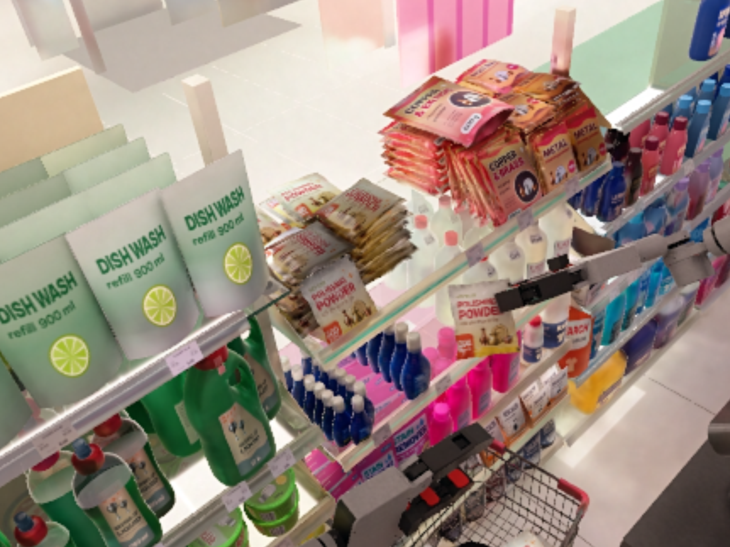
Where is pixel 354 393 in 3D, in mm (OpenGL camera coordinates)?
(-22, -257, -1397)

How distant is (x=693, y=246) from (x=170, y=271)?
1022 mm

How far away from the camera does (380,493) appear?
960 millimetres

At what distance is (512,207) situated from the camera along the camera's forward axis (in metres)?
1.439

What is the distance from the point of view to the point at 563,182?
4.997 feet

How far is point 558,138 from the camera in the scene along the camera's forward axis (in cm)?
149.2

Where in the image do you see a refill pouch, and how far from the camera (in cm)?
(149, 290), 88.7 cm

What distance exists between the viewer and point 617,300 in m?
2.148

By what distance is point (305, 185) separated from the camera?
4.659 ft

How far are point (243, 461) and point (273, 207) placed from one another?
20.92 inches

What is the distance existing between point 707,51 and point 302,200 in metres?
1.217

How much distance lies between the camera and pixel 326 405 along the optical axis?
53.58 inches

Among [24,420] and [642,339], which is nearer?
[24,420]

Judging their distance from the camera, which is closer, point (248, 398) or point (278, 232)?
point (248, 398)

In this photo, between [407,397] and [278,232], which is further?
[407,397]

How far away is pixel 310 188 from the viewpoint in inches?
55.43

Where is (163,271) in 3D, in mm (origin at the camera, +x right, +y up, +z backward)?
(-280, 2, -898)

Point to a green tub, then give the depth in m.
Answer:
[285,524], 1.334 m

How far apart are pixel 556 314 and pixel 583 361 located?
0.333 metres
